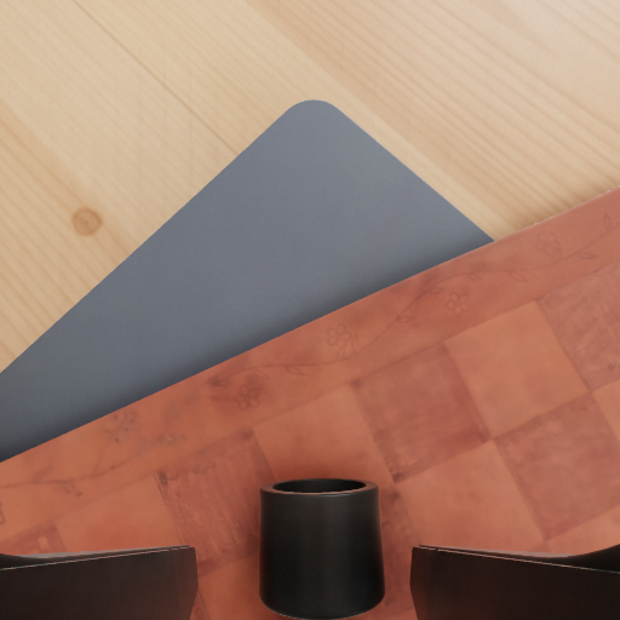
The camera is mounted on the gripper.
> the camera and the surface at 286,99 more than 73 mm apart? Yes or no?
Yes
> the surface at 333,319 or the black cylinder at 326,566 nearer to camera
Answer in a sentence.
Between the surface at 333,319 and the black cylinder at 326,566, the one closer to the camera is the black cylinder at 326,566.
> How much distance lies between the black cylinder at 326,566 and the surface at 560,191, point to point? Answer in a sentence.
Between the black cylinder at 326,566 and the surface at 560,191, the distance is 128 mm.
